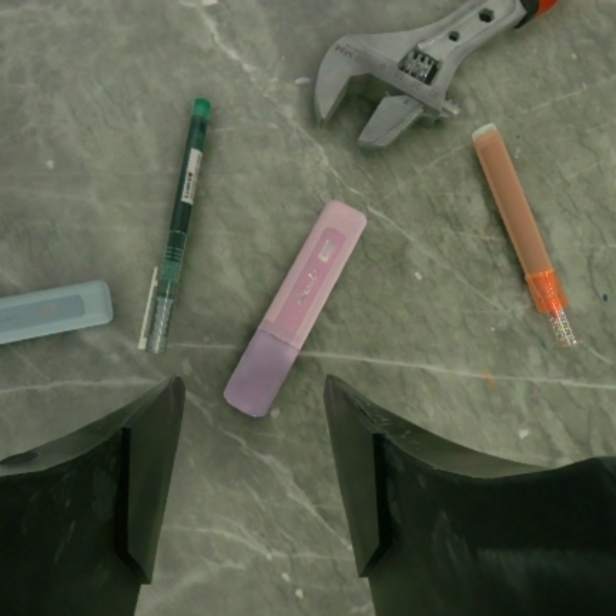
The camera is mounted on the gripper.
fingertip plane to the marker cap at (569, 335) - 35 mm
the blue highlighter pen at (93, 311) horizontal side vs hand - left
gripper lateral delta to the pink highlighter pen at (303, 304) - 24 mm to the right
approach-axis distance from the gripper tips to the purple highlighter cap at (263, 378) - 19 mm
